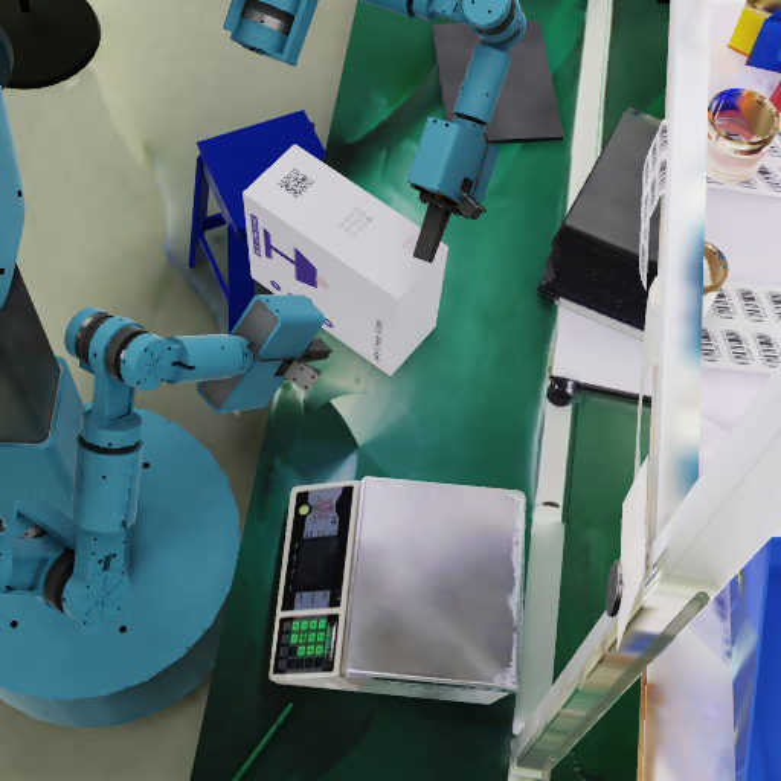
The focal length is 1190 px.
Prompt: How far does the camera sit from the weighing scale at [423, 539]?
1: 0.77 m
2: 1.52 m
Response: 2

